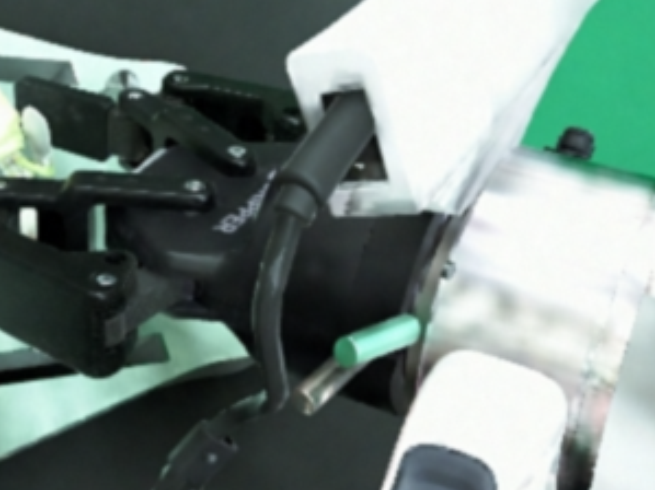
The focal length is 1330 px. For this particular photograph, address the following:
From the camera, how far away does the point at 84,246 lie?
0.38m

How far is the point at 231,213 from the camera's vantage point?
0.38 metres

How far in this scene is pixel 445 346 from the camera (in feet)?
1.08

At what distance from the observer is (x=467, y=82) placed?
11.22 inches

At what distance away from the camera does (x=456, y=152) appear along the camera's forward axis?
11.36 inches

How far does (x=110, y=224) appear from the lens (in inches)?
14.95

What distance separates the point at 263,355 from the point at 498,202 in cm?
9.6

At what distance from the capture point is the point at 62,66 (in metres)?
0.50

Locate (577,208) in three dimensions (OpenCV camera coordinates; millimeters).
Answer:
(60, -9, 329)

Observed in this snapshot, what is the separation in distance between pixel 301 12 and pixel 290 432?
23.3cm

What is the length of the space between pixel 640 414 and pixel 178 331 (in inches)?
8.26

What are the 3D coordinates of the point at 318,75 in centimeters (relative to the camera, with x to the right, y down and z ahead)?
(-0.2, -3.4, 26.9)

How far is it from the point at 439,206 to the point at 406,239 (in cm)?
3.8

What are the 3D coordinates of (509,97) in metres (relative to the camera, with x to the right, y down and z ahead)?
(0.042, -0.034, 0.316)

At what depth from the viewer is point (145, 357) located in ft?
1.58

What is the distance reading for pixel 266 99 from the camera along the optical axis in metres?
0.44
